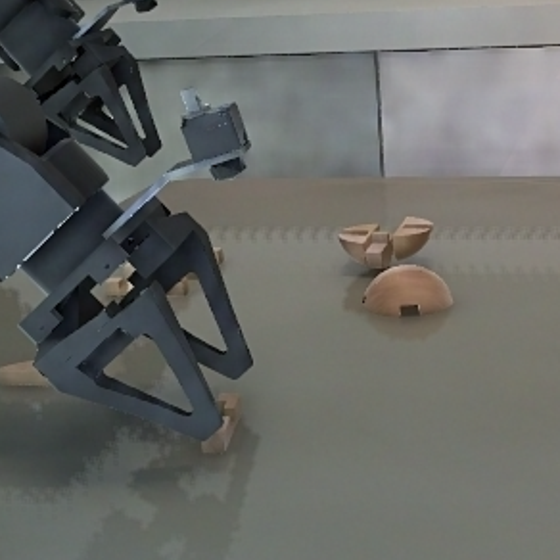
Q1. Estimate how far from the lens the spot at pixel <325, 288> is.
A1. 99.3 cm

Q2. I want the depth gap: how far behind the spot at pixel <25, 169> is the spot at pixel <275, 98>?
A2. 83.1 cm

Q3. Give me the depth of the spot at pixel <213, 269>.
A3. 77.5 cm

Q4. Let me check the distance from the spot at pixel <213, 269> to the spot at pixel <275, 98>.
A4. 76.5 cm

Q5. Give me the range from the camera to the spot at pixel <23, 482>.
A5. 70.5 cm

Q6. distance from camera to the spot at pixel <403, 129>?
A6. 148.7 cm

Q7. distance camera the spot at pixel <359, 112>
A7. 149.5 cm

